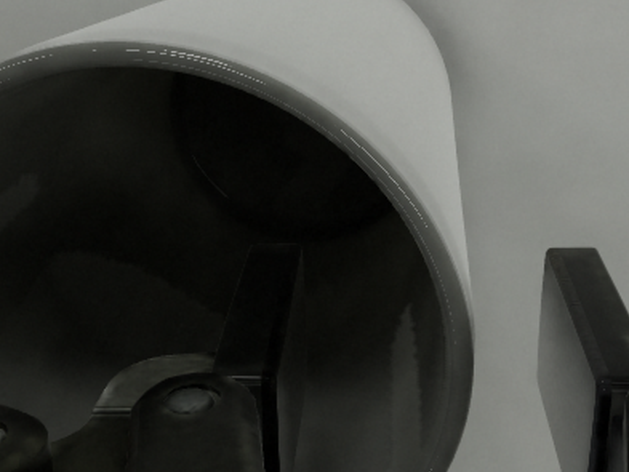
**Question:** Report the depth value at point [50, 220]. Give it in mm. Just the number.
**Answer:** 193

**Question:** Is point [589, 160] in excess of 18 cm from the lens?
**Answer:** Yes

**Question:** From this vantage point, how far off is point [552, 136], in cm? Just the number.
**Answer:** 25

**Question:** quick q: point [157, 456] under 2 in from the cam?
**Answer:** No

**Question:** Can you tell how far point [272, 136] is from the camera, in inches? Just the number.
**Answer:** 10

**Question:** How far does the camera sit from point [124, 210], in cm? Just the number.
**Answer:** 22

